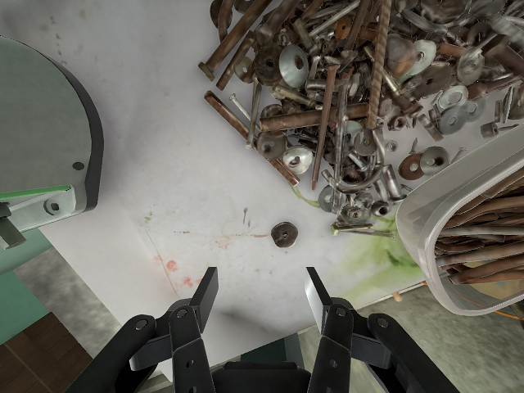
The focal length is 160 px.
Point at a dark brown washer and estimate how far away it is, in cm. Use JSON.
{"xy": [287, 228], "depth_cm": 19.2}
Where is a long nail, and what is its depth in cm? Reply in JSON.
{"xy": [255, 109], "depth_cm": 15.4}
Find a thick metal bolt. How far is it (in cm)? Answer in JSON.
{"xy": [389, 178], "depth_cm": 17.2}
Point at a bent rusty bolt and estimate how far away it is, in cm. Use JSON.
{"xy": [484, 271], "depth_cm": 14.5}
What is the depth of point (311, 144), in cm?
17.3
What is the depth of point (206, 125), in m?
0.172
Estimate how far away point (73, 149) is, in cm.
14.0
